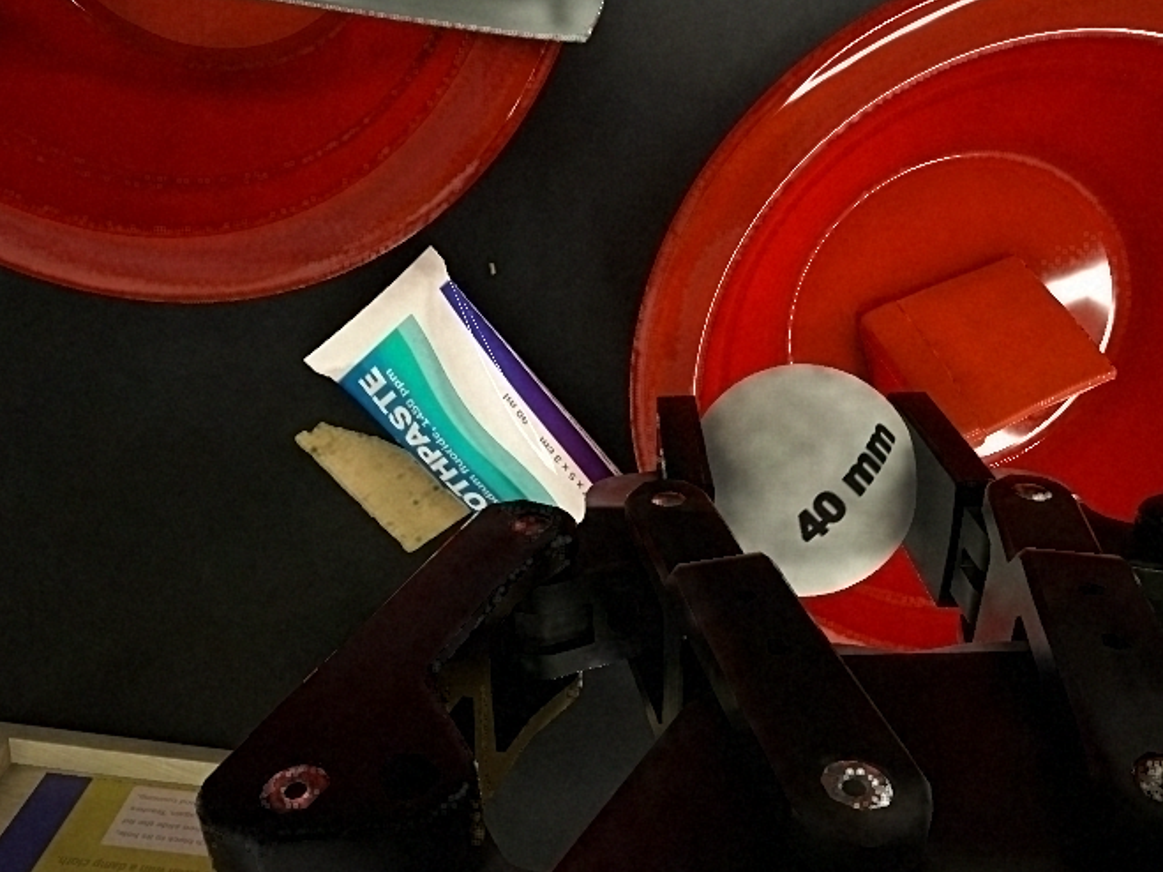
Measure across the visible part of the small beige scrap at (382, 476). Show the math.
Physical size ~ 4.6 cm
Endpoints: (326, 423), (441, 532)
Size in the image = sqrt((441 - 326)**2 + (532 - 423)**2) = 158 px
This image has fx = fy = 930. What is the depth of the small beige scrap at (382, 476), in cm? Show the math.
Depth = focal length * physical size / size in the image = 930 * 4.6 / 158 = 27.1 cm
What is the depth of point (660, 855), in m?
0.077
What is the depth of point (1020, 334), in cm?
22.8
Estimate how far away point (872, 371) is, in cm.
25.4
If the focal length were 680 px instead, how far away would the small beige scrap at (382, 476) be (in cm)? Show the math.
Depth = focal length * physical size / size in the image = 680 * 4.6 / 158 = 19.8 cm
